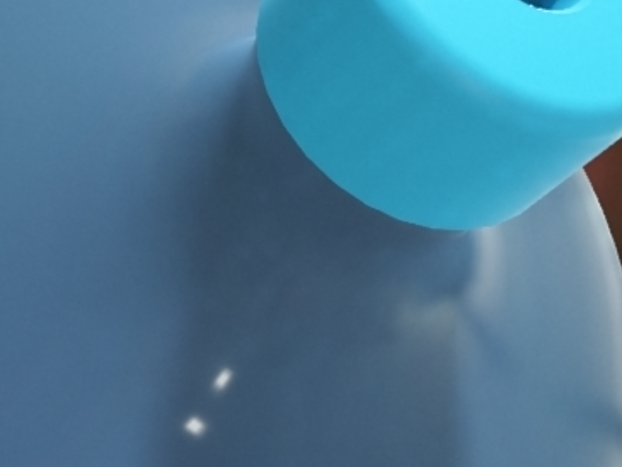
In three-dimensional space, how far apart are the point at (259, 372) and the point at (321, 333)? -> 0.014m
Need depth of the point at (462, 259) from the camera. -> 0.185m
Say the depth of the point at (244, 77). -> 0.150m
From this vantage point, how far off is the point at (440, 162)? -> 0.117m
